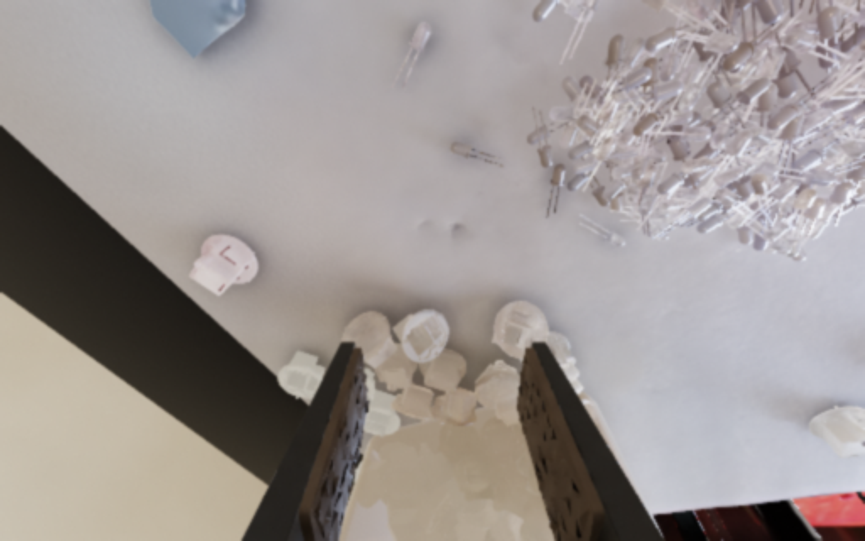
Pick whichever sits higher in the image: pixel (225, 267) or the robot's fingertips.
pixel (225, 267)

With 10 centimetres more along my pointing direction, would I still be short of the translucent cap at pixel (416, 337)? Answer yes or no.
no

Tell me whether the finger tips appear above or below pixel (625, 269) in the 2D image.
below

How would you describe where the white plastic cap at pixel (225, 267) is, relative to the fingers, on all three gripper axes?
11.0 centimetres left; 0.2 centimetres up; 7.7 centimetres forward

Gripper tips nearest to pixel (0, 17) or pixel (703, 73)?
pixel (703, 73)

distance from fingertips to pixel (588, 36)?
approximately 13.0 centimetres

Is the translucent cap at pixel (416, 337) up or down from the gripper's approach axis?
down

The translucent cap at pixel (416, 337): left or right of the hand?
left

